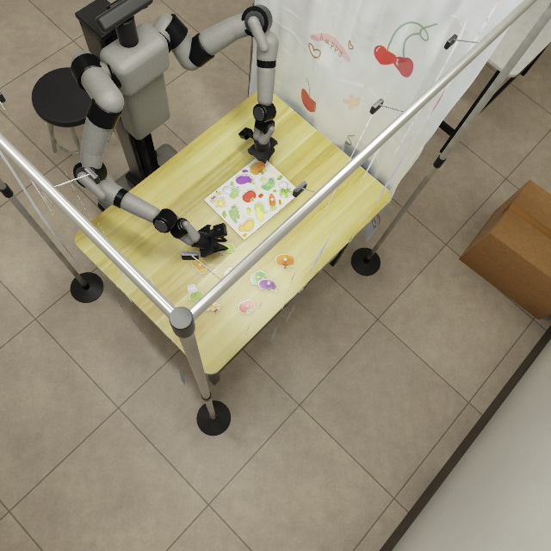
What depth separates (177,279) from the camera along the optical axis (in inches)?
71.15

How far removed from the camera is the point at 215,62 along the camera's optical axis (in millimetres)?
3053

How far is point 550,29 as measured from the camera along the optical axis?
237.9 cm

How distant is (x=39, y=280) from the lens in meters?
2.515

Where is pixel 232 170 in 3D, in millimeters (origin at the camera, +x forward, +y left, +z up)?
(1973, 166, 408)

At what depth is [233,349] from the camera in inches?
68.66

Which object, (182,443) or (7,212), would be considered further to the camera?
(7,212)

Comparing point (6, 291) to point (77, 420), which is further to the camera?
point (6, 291)

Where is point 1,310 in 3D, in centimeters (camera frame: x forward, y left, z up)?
(244.9, 132.6, -16.9)

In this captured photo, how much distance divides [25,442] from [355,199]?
179.6cm

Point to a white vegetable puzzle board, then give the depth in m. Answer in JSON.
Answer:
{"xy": [249, 213], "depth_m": 1.912}

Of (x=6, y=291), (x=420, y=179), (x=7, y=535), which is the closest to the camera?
(x=7, y=535)

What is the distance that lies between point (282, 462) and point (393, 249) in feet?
4.097

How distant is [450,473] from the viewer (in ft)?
7.551

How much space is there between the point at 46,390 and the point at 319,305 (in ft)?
4.489

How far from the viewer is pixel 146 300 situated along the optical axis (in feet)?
5.810

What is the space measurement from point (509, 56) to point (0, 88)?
267.1 centimetres

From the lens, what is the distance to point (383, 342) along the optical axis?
2.576 m
